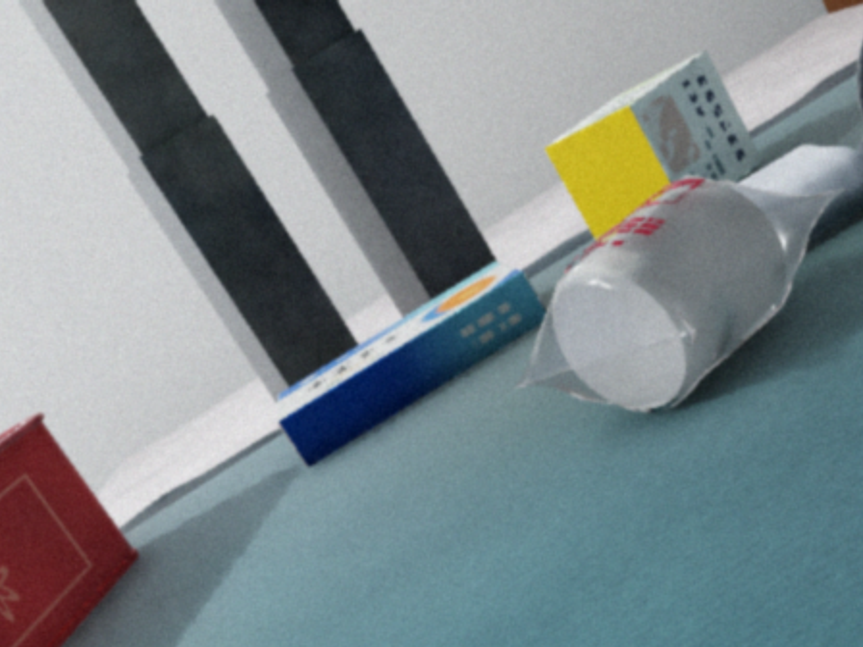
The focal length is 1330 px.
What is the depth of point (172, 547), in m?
0.436
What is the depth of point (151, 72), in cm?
68.2
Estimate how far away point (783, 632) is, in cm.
17.1
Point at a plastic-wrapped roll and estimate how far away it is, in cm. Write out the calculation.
Position in the image: (711, 262)
Edges: (618, 223), (734, 350)
Span in the image = sqrt((734 - 618)^2 + (350 - 223)^2) = 172 px
Actual span ≈ 3.6 cm
Depth = focal length * actual span / span in the image = 1330 * 3.6 / 172 = 27.8 cm
